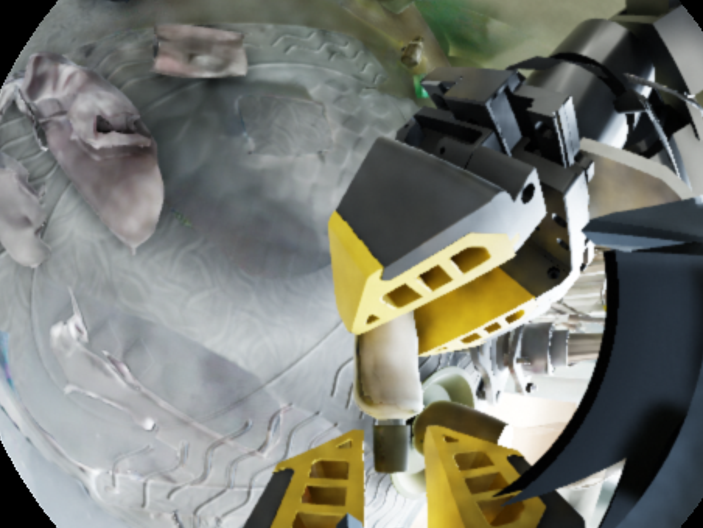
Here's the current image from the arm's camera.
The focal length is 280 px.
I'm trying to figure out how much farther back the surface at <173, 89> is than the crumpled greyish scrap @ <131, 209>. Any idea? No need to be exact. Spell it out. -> Two centimetres
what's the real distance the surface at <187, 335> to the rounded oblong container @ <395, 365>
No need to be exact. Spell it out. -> Eleven centimetres
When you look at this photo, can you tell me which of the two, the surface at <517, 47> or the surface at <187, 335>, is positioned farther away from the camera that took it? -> The surface at <517, 47>
